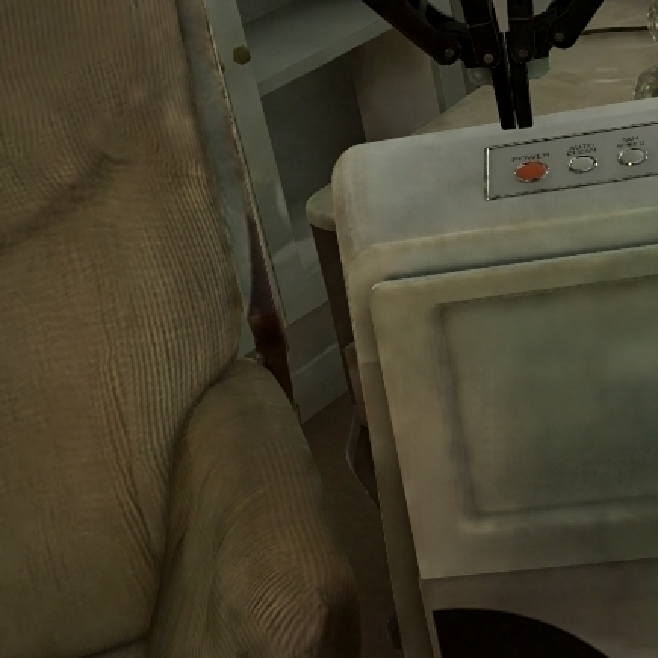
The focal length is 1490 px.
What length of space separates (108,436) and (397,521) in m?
0.391

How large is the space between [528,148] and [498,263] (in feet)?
0.257

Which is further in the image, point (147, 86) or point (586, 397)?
point (147, 86)

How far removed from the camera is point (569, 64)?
169.2 cm

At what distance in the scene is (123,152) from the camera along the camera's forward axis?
1.131 meters

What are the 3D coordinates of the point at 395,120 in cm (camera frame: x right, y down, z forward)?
(11.5, -35.9, 255.1)

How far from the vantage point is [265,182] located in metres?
2.086

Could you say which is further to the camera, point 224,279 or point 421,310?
point 224,279

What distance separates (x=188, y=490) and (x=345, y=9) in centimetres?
141.0

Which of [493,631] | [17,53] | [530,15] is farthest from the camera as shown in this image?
[17,53]

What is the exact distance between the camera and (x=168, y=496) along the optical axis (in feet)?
3.681

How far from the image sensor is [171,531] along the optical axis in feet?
3.606

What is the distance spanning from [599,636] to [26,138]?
0.588 m

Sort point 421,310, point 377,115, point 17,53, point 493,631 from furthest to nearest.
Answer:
1. point 377,115
2. point 17,53
3. point 493,631
4. point 421,310

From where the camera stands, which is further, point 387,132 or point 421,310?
point 387,132

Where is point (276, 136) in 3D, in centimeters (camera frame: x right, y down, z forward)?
(-8.8, -32.0, 247.0)

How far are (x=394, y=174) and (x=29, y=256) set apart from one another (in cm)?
42.7

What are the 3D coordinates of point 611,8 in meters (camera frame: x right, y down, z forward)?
(0.354, -0.401, 1.846)

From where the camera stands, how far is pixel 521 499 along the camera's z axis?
0.763 m

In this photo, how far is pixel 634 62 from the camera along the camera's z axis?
1.650 m

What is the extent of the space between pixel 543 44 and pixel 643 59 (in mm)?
986

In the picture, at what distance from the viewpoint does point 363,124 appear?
2613 millimetres

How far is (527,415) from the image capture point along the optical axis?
0.749m
